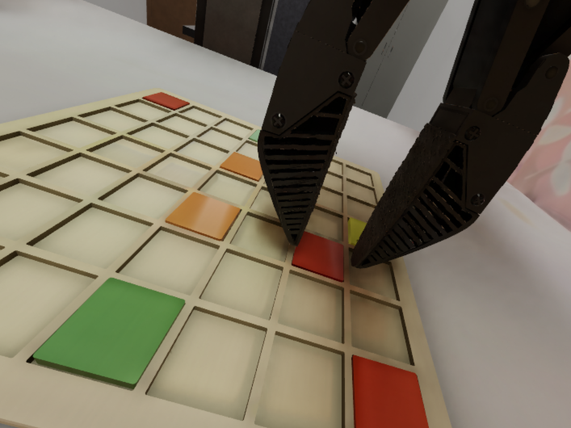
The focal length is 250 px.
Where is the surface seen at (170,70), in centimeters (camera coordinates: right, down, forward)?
(-13.1, -16.8, 30.3)

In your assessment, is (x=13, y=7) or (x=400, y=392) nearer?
(x=400, y=392)

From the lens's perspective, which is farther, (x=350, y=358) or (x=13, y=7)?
(x=13, y=7)

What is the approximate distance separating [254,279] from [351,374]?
4.9 cm

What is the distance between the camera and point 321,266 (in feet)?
0.39

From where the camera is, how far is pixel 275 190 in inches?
3.86

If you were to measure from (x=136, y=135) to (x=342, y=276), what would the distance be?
153mm

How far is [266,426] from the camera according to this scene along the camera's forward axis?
0.07 meters

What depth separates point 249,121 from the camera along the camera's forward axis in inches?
9.99

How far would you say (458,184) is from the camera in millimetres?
86

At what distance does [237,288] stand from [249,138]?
14.5cm

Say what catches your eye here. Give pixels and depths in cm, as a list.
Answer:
- orange tile (204, 209): 12.6 cm

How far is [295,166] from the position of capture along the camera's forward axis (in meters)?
0.09

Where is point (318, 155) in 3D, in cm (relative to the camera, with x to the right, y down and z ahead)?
(1.2, -2.1, 8.6)

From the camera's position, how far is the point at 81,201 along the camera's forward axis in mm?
111

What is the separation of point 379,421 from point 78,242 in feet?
0.39

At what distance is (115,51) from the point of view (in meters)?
0.29
